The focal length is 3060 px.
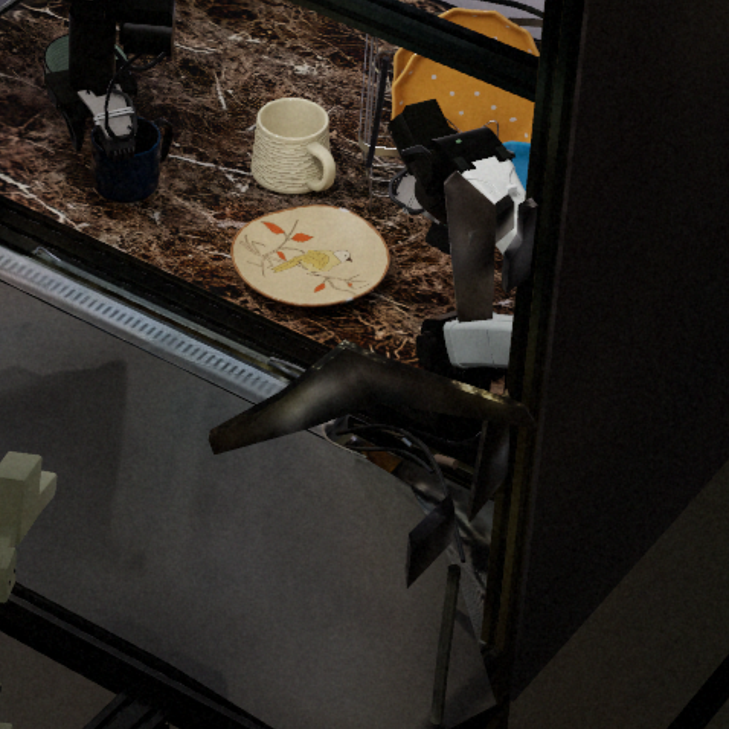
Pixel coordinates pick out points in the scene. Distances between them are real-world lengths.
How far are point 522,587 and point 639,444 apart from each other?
238 millimetres

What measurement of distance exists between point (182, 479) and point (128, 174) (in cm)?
51.5

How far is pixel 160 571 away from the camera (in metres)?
3.347

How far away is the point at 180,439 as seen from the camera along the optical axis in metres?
3.512

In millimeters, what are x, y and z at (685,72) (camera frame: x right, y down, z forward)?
(318, -290, 3040)

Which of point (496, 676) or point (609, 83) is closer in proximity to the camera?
point (609, 83)

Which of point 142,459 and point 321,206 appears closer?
point 142,459

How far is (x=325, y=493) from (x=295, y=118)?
65.4cm

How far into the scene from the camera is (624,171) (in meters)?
3.005

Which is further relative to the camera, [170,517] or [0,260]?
[0,260]

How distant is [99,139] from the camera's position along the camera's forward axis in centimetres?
382.4

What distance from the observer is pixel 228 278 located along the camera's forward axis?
3750mm

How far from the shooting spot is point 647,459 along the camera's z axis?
134.44 inches

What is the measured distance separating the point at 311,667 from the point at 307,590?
11.5 cm

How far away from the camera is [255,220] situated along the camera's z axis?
380.3cm

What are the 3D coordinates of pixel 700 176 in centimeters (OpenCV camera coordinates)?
(35.1, -19.6, 319.7)

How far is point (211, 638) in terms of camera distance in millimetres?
3273
